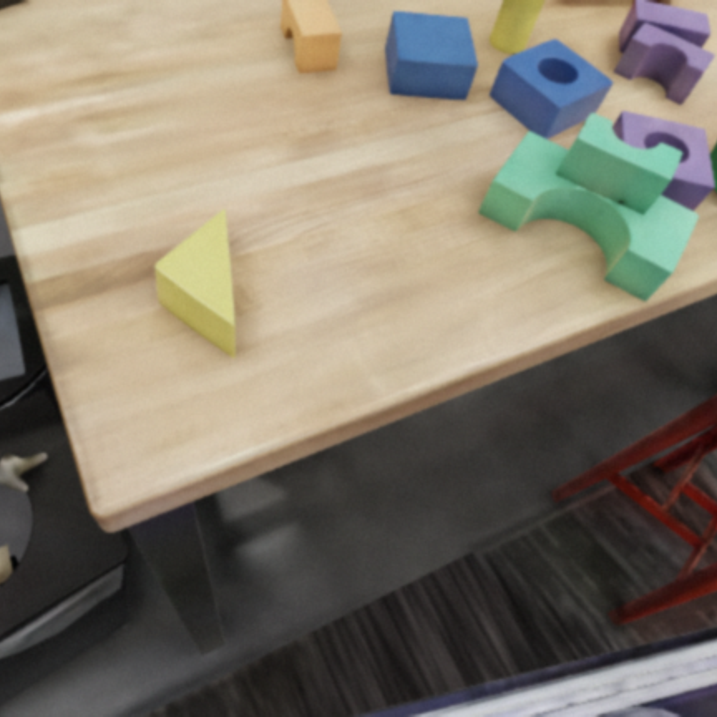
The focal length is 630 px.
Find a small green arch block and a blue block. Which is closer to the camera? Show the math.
Small green arch block: pixel (618, 160), depth ≈ 47.5 cm
Blue block: pixel (531, 95), depth ≈ 57.3 cm
Depths: 47.5 < 57.3
Closer: small green arch block
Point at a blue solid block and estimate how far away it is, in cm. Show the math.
Pixel: (427, 52)
Edges: (385, 52), (476, 59)
Size in the image = sqrt((476 - 385)^2 + (59 - 52)^2) = 91 px
Actual size ≈ 8.9 cm
Depth = focal length * actual size / size in the image = 630 * 8.9 / 91 = 61.6 cm
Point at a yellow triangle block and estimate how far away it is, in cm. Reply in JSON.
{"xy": [206, 312], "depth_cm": 41.9}
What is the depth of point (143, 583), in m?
1.286
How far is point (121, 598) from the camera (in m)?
1.023
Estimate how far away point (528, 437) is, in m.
1.548
